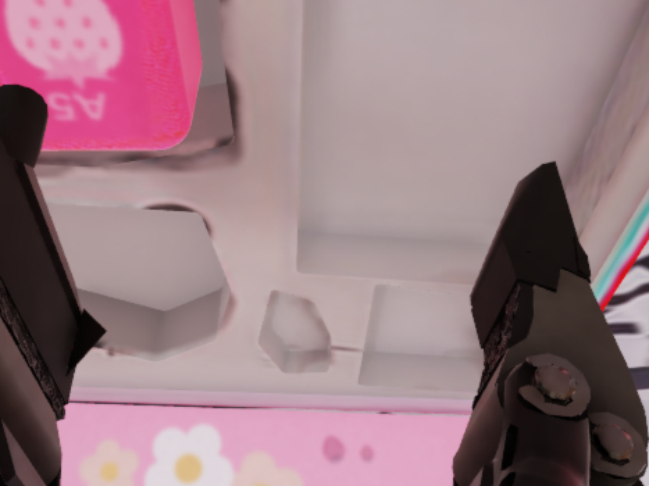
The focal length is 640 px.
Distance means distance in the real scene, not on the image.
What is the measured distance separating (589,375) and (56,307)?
90mm

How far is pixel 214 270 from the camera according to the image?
24.5cm

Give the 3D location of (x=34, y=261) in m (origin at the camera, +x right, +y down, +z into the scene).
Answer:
(-0.049, 0.003, 0.104)

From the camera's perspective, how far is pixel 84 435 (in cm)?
26.2

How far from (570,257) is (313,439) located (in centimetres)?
18.1

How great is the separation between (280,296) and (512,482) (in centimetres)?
16.5

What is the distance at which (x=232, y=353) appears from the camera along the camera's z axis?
24.6 cm

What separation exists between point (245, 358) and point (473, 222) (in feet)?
0.331

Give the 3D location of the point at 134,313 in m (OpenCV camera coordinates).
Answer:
(-0.080, 0.029, 0.260)

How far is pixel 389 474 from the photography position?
0.865 feet

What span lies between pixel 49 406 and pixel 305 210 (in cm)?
11.6

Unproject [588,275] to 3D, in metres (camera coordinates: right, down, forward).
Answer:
(0.041, 0.005, 0.107)

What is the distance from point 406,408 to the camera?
0.271 m

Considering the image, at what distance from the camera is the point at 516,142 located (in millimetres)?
189

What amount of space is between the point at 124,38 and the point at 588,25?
0.362ft

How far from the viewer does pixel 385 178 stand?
199 mm

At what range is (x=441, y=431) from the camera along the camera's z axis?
0.887ft

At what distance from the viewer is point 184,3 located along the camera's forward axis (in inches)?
5.79
